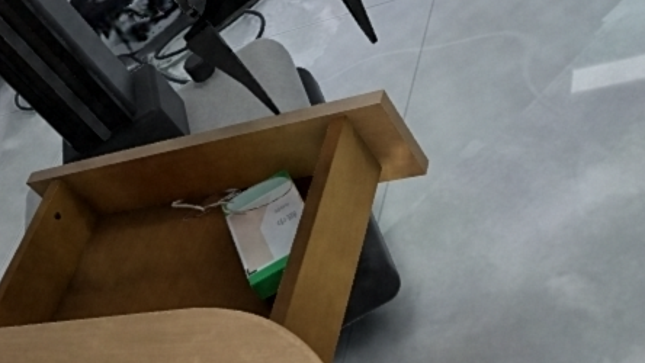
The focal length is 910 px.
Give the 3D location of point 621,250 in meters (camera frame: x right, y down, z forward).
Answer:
(0.333, 0.078, 1.014)

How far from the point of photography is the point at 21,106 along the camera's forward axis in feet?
6.75

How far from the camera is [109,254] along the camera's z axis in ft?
2.94

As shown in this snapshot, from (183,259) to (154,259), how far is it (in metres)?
0.04

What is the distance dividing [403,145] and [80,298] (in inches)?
13.91

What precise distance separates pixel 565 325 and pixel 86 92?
2.119ft

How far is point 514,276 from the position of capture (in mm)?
1063

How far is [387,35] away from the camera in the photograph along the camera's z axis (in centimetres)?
152.1

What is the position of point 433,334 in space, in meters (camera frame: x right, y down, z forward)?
(0.132, 0.182, 1.066)

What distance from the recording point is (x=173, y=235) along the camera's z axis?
2.829 ft

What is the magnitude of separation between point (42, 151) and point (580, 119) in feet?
3.77

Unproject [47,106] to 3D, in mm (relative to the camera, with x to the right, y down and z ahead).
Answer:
(-342, -92, 1134)

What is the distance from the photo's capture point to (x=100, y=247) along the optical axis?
2.992ft

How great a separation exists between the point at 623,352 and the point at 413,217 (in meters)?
0.36

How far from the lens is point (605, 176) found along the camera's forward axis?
1.09 metres

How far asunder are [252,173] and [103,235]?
19.3 cm

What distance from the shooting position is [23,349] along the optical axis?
0.67 m

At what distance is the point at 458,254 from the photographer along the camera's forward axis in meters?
1.13
